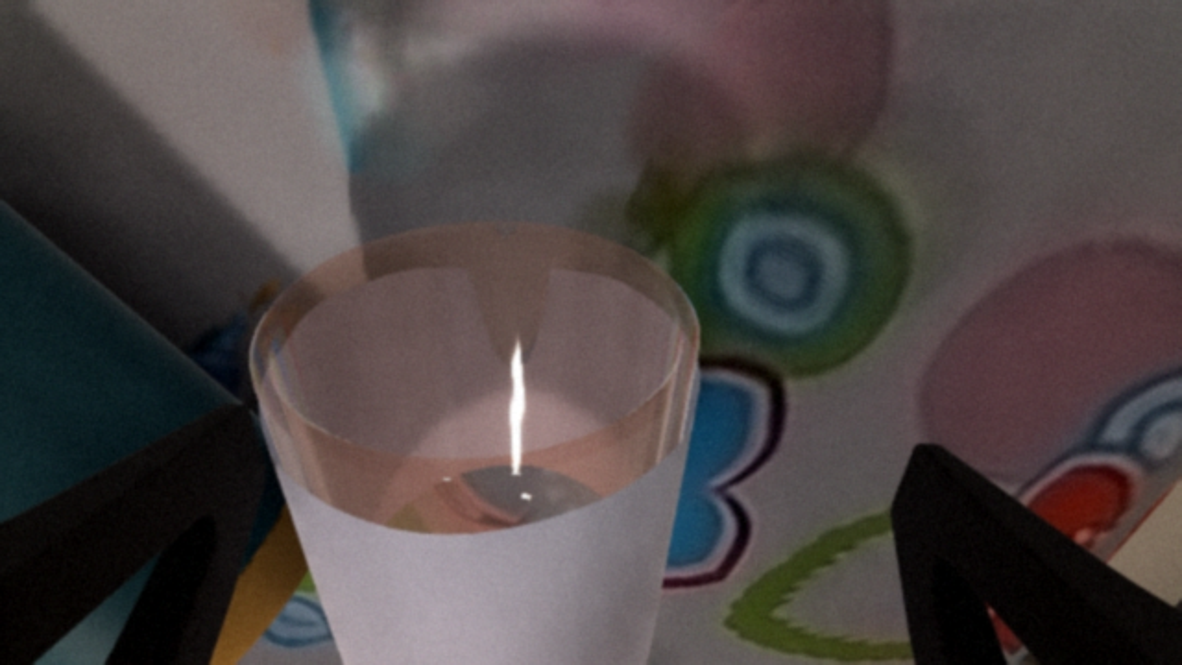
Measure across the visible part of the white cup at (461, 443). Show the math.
True size: about 6.1 cm
Opposite edges: (268, 443), (688, 443)
Size in pixels = 688 - 268 = 420 px
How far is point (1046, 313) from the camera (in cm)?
16.5
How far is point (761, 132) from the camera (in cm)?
14.5
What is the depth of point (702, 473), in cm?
19.3
